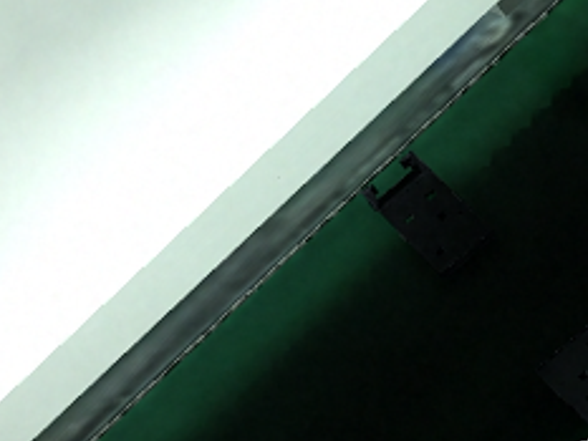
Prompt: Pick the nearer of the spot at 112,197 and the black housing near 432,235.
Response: the spot at 112,197

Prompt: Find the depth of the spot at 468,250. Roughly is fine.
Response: 1.9 m

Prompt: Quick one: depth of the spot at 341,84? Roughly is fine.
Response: 1.1 m

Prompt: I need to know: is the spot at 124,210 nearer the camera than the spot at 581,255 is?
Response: yes

